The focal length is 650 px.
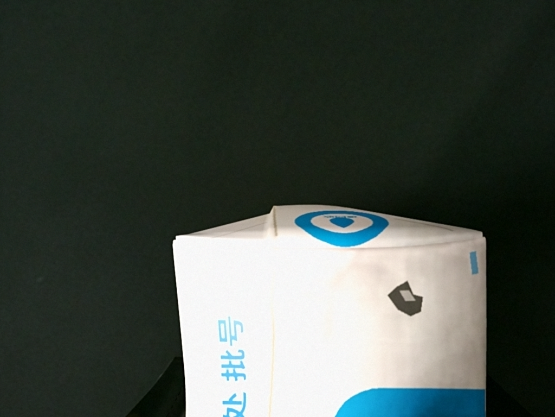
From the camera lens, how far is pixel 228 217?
214mm

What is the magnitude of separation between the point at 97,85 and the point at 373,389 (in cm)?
14.5

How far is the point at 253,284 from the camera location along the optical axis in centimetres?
8.7

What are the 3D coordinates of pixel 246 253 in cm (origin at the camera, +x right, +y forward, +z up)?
(-0.4, 8.8, -0.6)

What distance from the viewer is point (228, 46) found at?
0.20 m

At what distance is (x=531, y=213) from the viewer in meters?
0.21

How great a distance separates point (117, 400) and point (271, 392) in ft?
0.55

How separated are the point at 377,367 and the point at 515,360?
168mm

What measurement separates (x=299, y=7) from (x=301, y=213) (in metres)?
0.11

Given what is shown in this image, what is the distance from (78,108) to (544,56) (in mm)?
143

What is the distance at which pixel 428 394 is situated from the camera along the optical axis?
0.279ft

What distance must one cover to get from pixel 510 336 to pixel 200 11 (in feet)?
0.50

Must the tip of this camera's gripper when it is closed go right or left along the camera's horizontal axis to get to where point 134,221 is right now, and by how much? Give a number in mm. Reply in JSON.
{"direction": "left", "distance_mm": 55}

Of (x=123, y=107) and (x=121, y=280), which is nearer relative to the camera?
(x=123, y=107)

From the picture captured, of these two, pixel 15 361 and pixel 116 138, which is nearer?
pixel 116 138

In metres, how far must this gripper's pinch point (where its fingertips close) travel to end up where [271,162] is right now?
0.10

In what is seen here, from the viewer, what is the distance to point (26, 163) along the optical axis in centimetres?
20.7

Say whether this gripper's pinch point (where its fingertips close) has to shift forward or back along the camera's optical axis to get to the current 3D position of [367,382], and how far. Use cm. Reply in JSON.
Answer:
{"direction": "back", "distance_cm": 3.4}

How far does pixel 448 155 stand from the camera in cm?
20.7

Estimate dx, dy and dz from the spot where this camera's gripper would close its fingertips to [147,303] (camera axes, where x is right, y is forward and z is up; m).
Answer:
(-0.052, 0.104, 0.001)

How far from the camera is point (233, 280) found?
0.287 feet

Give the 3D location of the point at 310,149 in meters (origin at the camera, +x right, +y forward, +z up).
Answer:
(0.010, 0.206, 0.019)

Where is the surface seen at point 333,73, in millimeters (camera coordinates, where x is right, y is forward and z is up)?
(17, 198, 41)

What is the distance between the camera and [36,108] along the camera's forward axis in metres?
0.20
